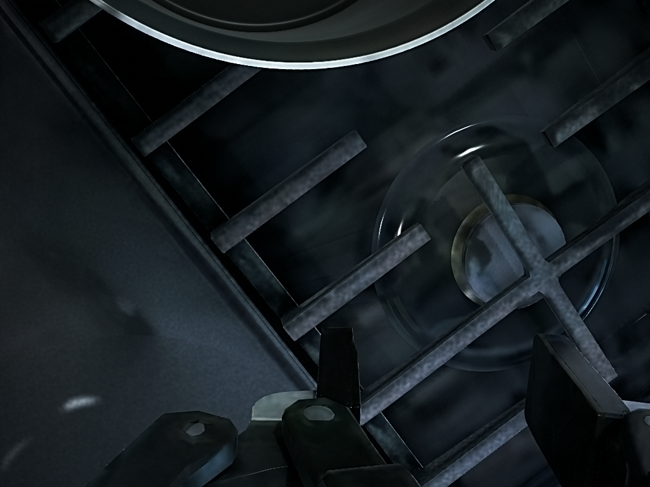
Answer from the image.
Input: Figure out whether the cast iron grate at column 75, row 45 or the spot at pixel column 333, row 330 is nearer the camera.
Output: spot at pixel column 333, row 330
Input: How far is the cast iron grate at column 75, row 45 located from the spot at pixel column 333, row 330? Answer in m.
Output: 0.237
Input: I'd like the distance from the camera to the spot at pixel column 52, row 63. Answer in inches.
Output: 12.6
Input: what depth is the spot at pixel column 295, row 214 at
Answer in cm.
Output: 40.6
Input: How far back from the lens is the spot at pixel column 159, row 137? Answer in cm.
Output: 33.4
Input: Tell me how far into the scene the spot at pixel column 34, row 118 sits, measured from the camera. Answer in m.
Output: 0.326
